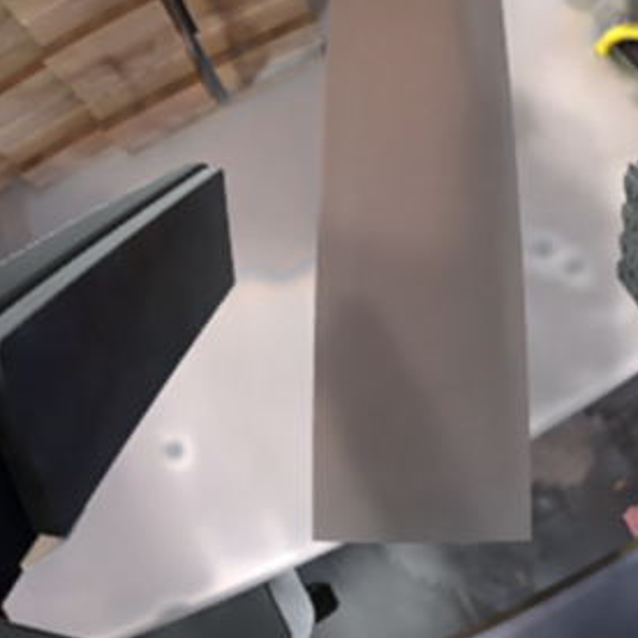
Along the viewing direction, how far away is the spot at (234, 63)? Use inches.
9.5 in, roughly.
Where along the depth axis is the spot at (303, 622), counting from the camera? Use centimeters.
Roughly 81.4 cm from the viewpoint.
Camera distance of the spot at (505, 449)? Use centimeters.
Looks like 12.8 cm.
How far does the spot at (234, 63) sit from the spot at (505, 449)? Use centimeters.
18.6 cm or so.
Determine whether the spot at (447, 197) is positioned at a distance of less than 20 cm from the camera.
yes
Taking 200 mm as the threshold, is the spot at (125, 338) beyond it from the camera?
no
